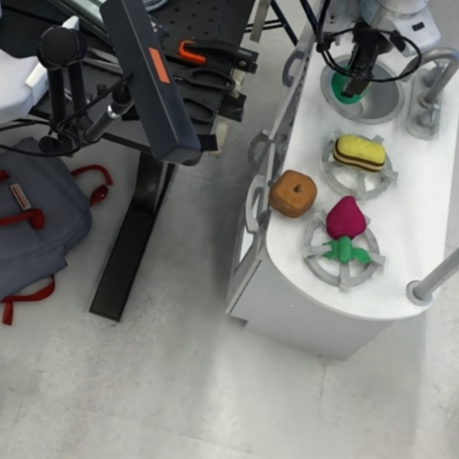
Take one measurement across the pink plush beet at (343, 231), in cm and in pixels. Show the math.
Actual size ≈ 10.5 cm
Edges: (340, 200), (347, 262)
Apparent size = sqrt((347 - 340)^2 + (262 - 200)^2) = 62 px
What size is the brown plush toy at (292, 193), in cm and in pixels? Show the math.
Actual size ≈ 7.4 cm
Edges: (281, 213), (304, 175)
Apparent size = sqrt((304 - 281)^2 + (213 - 175)^2) = 44 px
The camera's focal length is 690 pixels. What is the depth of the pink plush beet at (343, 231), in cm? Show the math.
Depth = focal length * actual size / apparent size = 690 * 10.5 / 62 = 116.9 cm
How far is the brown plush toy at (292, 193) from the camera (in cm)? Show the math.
Depth = focal length * actual size / apparent size = 690 * 7.4 / 44 = 116.0 cm
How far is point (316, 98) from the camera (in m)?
1.294
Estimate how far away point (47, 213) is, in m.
1.530
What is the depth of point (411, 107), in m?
1.299
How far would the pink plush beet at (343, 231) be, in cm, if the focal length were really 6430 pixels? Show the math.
Depth = focal length * actual size / apparent size = 6430 * 10.5 / 62 = 1089.0 cm
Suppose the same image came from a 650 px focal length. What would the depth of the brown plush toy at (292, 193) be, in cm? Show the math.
Depth = focal length * actual size / apparent size = 650 * 7.4 / 44 = 109.3 cm
